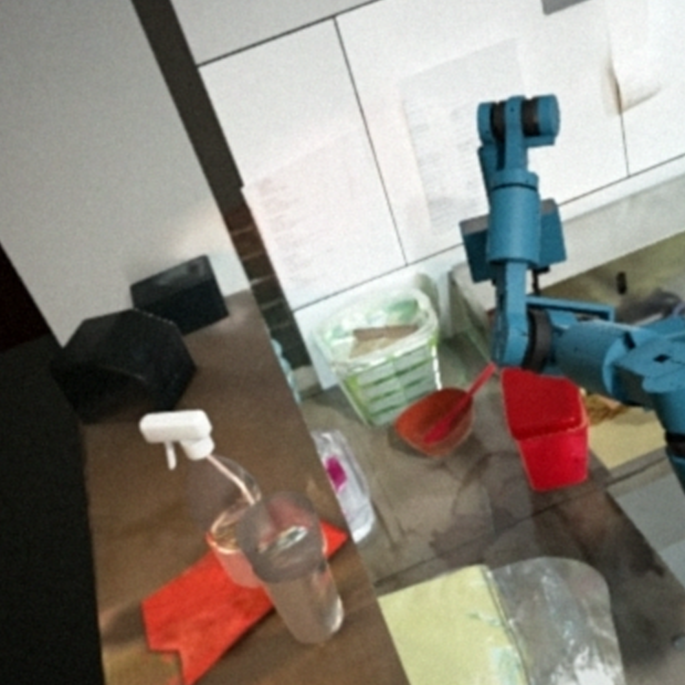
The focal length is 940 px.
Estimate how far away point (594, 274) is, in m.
1.67
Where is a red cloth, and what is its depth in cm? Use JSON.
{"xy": [207, 598], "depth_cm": 111.6}
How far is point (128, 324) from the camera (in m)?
1.44
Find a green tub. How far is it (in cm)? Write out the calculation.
Pixel: (417, 358)
Opposite edges: (339, 383), (438, 320)
Apparent span = √((438 − 339)² + (383 − 320)²) = 117 px
Actual span ≈ 20.5 cm
Depth = focal length × actual span ÷ apparent span = 940 × 20.5 ÷ 117 = 164.7 cm
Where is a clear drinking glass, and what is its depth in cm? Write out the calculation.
Pixel: (273, 547)
Opposite edges: (266, 497), (315, 642)
Apparent span = √((315 − 266)² + (642 − 497)²) = 153 px
Actual span ≈ 17.0 cm
Depth = focal length × actual span ÷ apparent span = 940 × 17.0 ÷ 153 = 104.4 cm
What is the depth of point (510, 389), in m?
1.49
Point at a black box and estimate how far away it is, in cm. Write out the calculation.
Pixel: (108, 380)
Opposite edges: (58, 383), (188, 349)
Apparent span = √((188 − 58)² + (383 − 349)²) = 134 px
Actual span ≈ 20.0 cm
Depth = focal length × actual span ÷ apparent span = 940 × 20.0 ÷ 134 = 140.3 cm
